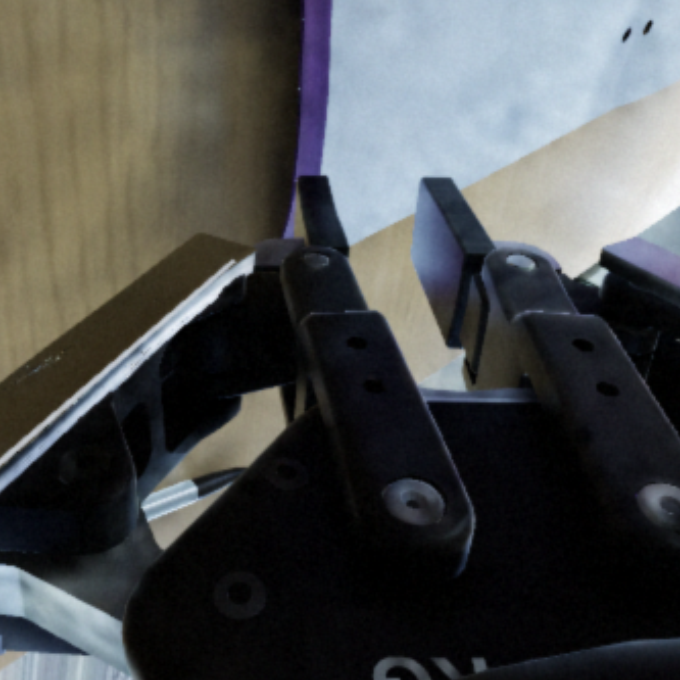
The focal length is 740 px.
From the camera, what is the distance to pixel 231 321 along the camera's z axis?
0.394ft

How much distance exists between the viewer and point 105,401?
0.09 meters

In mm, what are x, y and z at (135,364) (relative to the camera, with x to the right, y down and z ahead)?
(-28, 3, 98)

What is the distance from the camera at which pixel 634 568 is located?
0.08 m

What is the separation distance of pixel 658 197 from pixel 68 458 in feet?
1.70

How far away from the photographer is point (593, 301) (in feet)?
0.44

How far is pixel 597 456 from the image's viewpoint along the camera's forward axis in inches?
3.47

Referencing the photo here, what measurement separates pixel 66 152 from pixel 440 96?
0.14m

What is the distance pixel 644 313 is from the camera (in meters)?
0.12

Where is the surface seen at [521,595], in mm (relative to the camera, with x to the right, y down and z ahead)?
(17, 24, 80)

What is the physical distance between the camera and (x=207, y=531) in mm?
81

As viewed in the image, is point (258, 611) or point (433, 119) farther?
point (433, 119)

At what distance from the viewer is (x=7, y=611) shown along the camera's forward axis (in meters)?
0.09

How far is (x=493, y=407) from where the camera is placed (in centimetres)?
10.3

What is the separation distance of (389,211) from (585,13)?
120 millimetres

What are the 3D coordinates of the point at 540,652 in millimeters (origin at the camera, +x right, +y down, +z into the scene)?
(17, 28, 75)

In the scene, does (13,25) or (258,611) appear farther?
(13,25)

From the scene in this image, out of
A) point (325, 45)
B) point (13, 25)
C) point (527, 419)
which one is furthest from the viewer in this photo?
point (325, 45)

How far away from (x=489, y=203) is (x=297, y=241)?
212 millimetres

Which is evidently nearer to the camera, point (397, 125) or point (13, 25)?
point (13, 25)

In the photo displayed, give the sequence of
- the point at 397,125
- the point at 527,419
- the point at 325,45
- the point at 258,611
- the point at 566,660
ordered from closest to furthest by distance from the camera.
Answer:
the point at 566,660
the point at 258,611
the point at 527,419
the point at 325,45
the point at 397,125

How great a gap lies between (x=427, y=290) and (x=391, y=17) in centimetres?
9.2

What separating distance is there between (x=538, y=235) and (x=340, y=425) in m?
0.34
